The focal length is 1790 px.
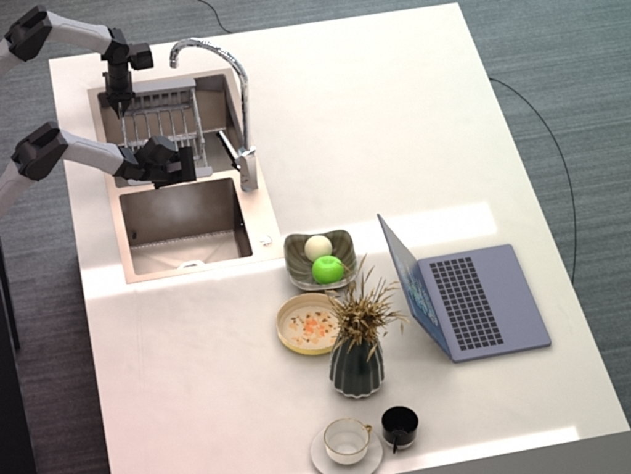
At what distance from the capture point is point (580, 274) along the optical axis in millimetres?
5580

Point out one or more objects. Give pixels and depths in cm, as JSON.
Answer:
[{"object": "laptop", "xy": [481, 300], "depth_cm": 442.4}, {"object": "black cup", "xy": [403, 420], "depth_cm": 415.6}, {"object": "white cup", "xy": [344, 438], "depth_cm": 412.6}, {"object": "chrome faucet", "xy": [242, 163], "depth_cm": 464.5}, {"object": "grey dish rack", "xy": [154, 87], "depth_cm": 498.9}]

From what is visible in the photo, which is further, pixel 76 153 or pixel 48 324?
pixel 48 324

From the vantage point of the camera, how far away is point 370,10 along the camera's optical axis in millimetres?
6473

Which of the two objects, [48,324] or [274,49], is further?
[48,324]

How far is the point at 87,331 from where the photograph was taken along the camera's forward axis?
17.825ft

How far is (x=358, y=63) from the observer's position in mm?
5061

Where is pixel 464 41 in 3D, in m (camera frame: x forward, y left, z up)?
(5.126, -0.429, 0.561)

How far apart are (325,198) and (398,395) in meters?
0.68

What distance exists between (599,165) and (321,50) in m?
1.27

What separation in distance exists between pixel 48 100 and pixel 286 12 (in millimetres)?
940

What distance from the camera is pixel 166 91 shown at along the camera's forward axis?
4.99 meters

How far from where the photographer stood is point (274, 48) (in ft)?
16.76

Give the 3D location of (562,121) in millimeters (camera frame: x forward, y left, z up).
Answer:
(6064, -837, 392)

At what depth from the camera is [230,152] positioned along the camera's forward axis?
4.67 metres

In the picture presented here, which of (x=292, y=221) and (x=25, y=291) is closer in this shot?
(x=292, y=221)

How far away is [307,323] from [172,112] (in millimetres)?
981

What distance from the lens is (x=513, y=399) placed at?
422.9 centimetres
